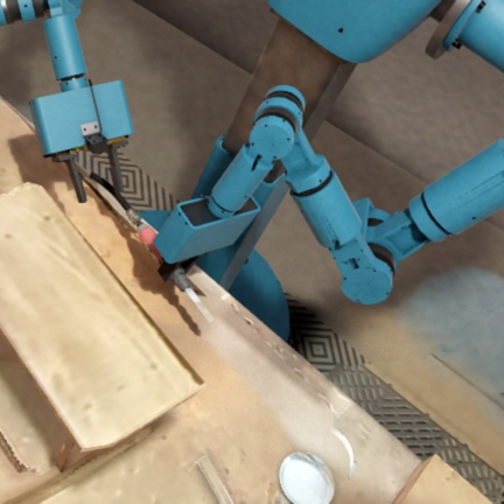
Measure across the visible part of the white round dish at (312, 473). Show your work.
Actual size ~ 8.5 cm
Edges: (280, 478), (333, 478)
Size in pixels = 333 - 280 = 53 px
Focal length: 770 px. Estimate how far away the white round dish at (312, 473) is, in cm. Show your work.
Distance from the camera = focal length * actual size / size in pixels = 770 * 8.5 / 53 = 123.5 cm
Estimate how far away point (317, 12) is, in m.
1.121
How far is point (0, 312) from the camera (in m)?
0.997
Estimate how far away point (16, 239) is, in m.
1.067
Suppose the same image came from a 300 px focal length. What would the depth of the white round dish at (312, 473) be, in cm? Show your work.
Distance from the camera = focal length * actual size / size in pixels = 300 * 8.5 / 53 = 48.1 cm
